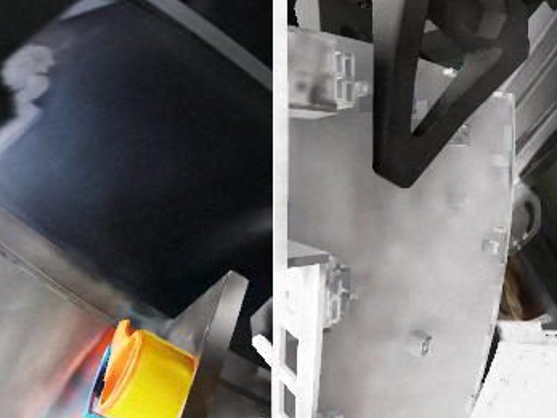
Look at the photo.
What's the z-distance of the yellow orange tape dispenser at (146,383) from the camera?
about 24.4 cm

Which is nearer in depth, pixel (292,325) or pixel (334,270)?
pixel (292,325)

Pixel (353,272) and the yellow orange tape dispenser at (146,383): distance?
about 21.0 cm

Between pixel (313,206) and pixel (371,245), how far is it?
about 2.8 cm

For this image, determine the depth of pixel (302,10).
about 13.3 cm

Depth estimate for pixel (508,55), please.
about 10.1 cm

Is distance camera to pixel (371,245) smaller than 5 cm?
no

